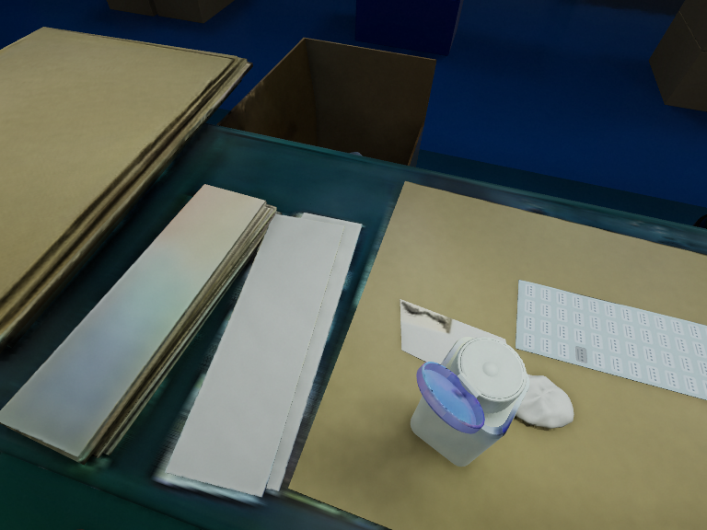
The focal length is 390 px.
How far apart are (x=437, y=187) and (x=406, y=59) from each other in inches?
23.28

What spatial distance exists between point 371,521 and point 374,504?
11 mm

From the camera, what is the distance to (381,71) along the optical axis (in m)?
1.00

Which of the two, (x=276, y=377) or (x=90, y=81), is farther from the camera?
(x=90, y=81)

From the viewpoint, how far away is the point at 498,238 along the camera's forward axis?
1.539ft

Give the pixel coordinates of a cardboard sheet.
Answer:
(8, 308)

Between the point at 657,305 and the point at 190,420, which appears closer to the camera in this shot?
the point at 190,420

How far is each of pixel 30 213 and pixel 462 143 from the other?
1.76m

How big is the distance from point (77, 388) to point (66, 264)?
13.8 centimetres

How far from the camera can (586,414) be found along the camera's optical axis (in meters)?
0.34

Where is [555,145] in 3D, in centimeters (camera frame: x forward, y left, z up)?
(187.3, -96.2, 56.7)

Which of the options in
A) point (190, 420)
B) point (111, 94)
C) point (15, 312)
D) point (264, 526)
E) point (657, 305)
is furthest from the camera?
point (111, 94)

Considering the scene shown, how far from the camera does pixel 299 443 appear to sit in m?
0.33

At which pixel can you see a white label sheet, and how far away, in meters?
(681, 359), 0.378 meters

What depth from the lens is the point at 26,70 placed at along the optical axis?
594 mm

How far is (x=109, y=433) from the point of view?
0.31 m

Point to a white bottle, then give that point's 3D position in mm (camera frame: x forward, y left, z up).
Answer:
(469, 418), at (220, -65, -85)

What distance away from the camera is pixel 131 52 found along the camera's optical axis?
63.9cm

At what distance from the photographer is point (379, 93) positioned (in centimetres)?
105.2

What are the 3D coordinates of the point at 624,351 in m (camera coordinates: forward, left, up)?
(0.382, -0.263, -0.083)
